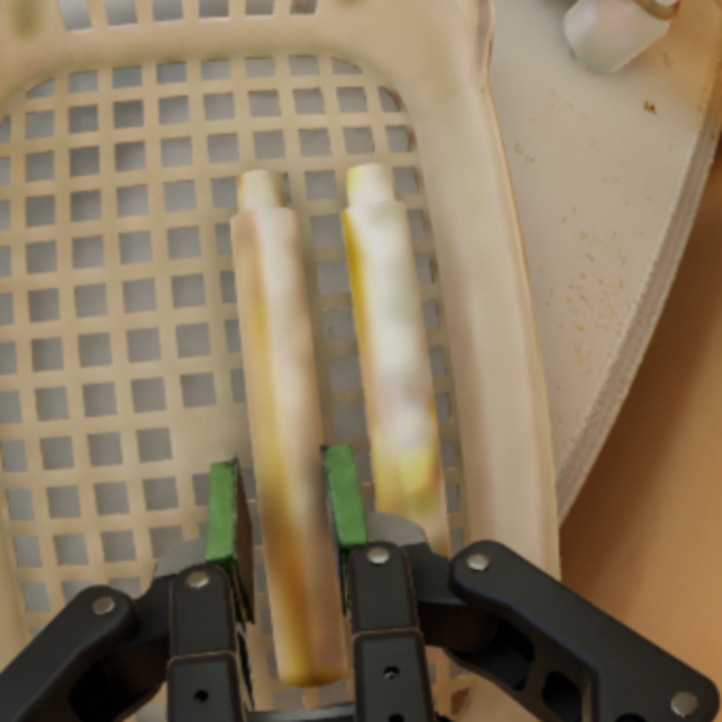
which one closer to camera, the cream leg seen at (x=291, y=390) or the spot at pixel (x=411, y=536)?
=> The spot at pixel (x=411, y=536)
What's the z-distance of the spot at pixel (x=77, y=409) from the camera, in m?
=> ~0.163 metres
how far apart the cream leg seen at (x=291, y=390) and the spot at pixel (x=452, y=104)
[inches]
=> ~3.9 inches
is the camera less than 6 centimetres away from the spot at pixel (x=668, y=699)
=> No
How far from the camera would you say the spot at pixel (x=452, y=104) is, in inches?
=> ~7.1 inches
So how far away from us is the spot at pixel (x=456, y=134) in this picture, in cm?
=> ~18.0 centimetres
